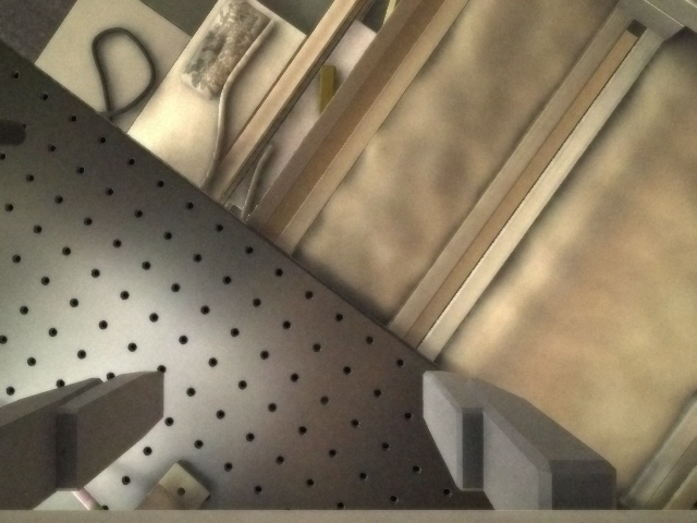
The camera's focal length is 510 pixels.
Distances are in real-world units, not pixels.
Going straight from the point at (630,320) to the point at (532,335) covers 67mm.
Going straight from the point at (620,11) to the point at (296,228) covers 265mm.
Going straight from the point at (193,68) to the point at (603,117) covers 483mm.
The point at (296,228) has a depth from the camera of 360mm.
The depth offset of the point at (193,68) relative to the point at (466,331) is 276mm.
The point at (620,11) appears at a camera distance of 349mm.
The scene depth at the point at (603,117) is 350mm.
From where the picture was taken, the point at (532,335) is about 355mm away.
